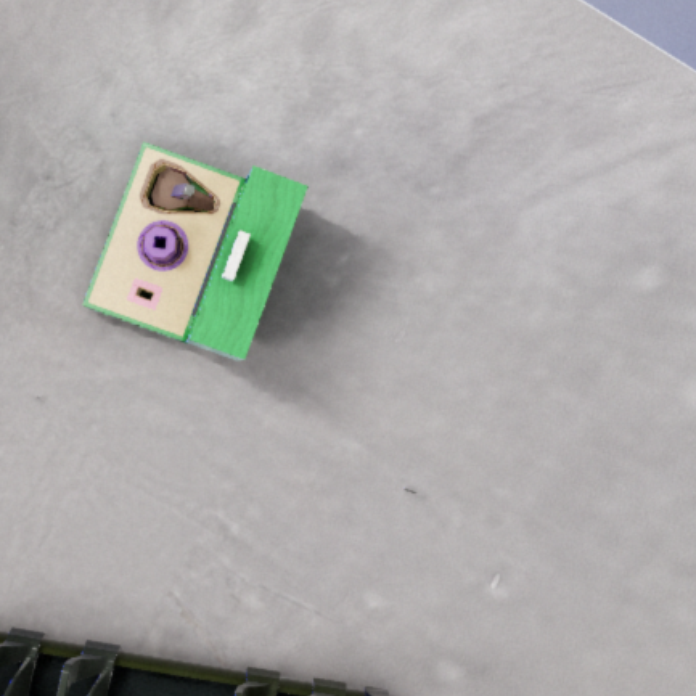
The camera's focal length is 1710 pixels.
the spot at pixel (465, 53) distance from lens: 1178 mm
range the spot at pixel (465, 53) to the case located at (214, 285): 257 mm
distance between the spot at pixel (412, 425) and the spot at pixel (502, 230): 147 mm
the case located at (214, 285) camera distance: 1068 mm
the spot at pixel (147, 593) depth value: 1151 mm
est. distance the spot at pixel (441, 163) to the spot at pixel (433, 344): 125 mm
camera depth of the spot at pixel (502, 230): 1173 mm
